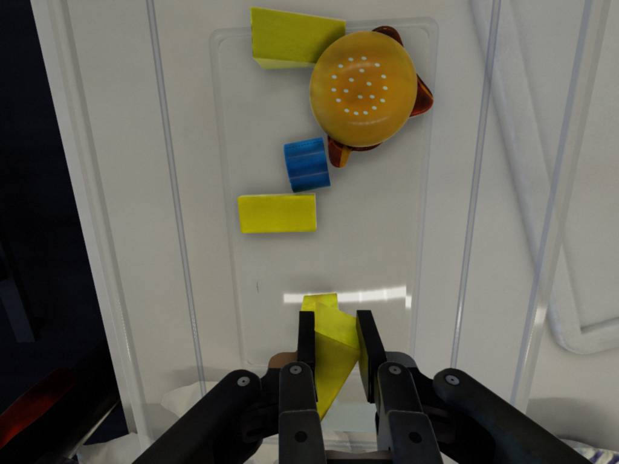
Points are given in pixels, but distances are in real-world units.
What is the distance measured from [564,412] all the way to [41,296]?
156.6 centimetres

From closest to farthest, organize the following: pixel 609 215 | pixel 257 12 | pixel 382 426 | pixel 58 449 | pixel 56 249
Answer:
pixel 382 426, pixel 257 12, pixel 609 215, pixel 58 449, pixel 56 249

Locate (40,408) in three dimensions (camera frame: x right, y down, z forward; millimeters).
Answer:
(-271, 177, 303)

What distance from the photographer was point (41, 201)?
1.070m

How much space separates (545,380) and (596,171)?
186mm

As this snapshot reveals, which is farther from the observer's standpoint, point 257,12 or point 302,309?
point 302,309

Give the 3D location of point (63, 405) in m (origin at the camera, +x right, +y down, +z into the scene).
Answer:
(-0.311, 0.219, 0.380)

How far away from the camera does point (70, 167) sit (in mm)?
252

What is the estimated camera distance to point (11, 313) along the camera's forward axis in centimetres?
109.0

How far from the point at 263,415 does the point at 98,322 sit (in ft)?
4.549

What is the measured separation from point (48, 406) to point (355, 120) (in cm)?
40.9

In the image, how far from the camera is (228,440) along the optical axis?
0.108m

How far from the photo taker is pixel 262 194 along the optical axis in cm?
23.9

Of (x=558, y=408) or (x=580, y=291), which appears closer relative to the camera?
(x=580, y=291)

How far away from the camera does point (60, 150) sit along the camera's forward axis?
3.337 ft

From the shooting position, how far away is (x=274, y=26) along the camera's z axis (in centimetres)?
19.2

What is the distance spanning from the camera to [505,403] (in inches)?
3.75
